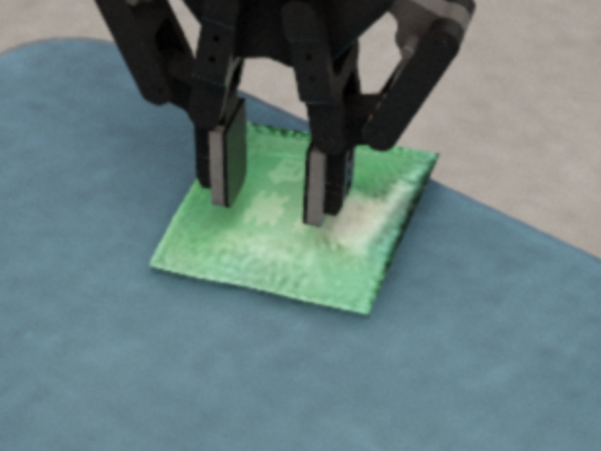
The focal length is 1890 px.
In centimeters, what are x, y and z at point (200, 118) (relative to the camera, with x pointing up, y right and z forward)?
(3.8, -3.5, 66.6)

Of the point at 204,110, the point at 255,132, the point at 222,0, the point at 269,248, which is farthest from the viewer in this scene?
the point at 255,132

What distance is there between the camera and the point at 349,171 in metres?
0.681

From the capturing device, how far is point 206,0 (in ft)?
2.045

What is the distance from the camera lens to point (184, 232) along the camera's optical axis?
0.724 meters

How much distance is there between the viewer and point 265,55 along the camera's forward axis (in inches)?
25.33

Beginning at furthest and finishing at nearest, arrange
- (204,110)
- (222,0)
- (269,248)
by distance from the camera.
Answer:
(269,248) → (204,110) → (222,0)

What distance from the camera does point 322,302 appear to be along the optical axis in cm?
69.5

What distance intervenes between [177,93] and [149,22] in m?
0.029

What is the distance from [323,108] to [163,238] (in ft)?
0.345

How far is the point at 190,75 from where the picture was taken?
26.35 inches

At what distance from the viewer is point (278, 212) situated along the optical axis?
72.0cm

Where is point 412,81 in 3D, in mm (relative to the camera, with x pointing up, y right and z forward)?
(48, 37, 630)

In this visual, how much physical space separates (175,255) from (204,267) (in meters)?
0.013

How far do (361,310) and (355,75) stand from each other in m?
0.089

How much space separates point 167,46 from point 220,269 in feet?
0.291

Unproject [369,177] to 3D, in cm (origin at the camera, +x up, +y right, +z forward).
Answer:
(1.9, 2.7, 73.9)

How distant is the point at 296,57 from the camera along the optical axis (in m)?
0.631

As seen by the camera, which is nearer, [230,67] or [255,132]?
[230,67]

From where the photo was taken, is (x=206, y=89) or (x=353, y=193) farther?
(x=353, y=193)

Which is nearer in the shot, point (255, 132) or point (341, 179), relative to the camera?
point (341, 179)

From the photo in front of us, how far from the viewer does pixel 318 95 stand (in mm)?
639

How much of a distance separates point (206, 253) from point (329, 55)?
0.114 metres
